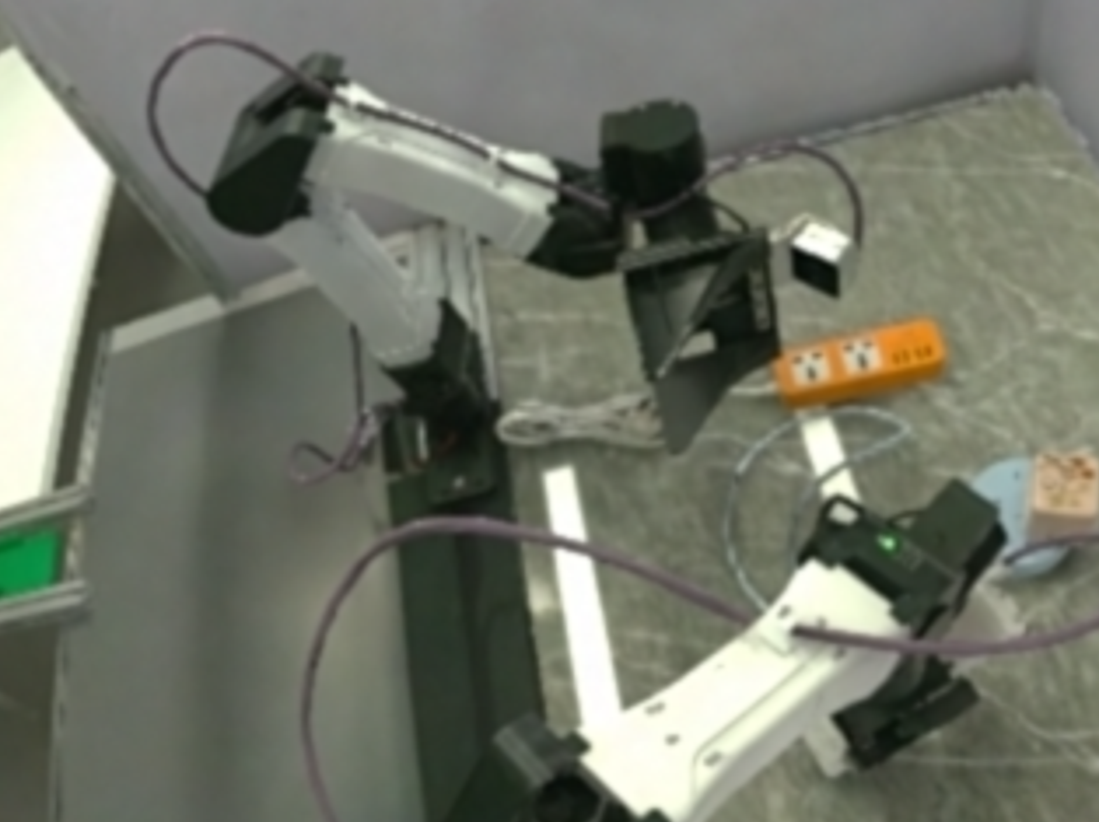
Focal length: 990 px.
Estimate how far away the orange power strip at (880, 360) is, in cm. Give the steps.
Real size ≈ 17.4 cm
Opposite edges: (766, 386), (944, 346)
Size in pixels = √((944 − 766)² + (386 − 346)²) = 182 px
Depth = focal length × real size ÷ size in pixels = 990 × 17.4 ÷ 182 = 94.6 cm
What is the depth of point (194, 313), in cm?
120.0
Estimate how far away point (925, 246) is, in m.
1.00
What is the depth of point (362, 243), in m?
0.77
